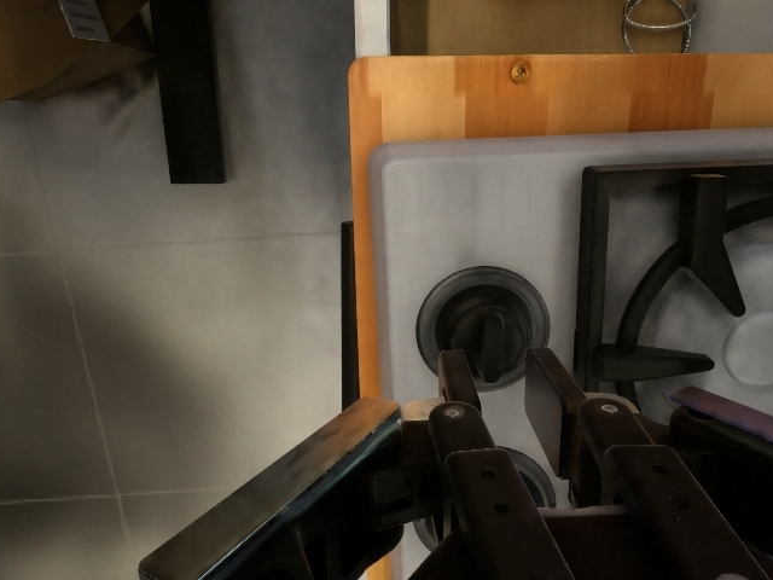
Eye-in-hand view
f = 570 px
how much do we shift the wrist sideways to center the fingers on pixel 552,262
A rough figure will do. 3 centimetres to the right, more or less.
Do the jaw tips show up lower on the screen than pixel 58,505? No.
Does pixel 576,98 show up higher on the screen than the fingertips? Yes.
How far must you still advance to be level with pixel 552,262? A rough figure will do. Around 4 centimetres to go.
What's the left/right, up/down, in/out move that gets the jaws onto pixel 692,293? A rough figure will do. Travel 8 centimetres to the right, 1 centimetre up and 4 centimetres forward.
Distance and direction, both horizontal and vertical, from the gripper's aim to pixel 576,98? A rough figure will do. Correction is 4 centimetres to the right and 8 centimetres up.
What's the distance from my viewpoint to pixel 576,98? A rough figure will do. Roughly 21 centimetres from the viewpoint.
